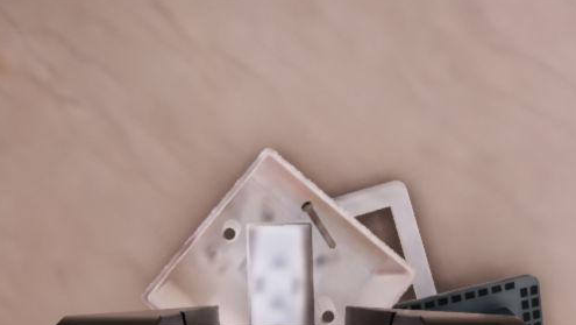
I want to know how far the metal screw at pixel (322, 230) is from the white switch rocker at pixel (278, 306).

4.4 cm

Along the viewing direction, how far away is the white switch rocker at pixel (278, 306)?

21.8 cm

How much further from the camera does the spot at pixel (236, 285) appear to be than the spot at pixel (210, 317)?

8.3 cm

